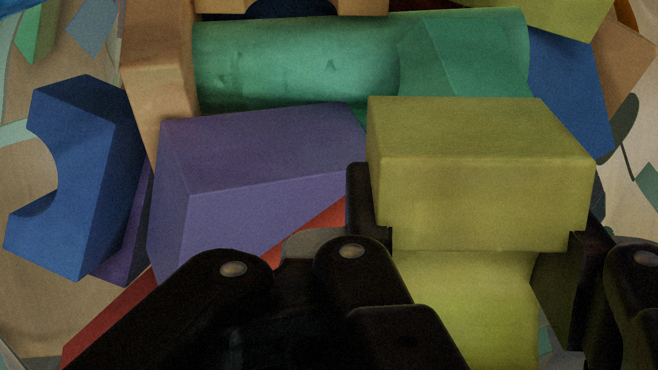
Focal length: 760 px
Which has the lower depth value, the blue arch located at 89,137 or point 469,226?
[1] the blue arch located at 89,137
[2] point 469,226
2

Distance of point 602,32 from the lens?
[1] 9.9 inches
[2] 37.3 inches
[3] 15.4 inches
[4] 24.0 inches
3

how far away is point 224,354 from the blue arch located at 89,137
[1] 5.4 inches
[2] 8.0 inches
2

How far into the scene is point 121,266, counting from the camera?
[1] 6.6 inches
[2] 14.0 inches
2

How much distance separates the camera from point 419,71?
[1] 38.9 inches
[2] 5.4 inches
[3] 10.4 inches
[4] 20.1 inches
3

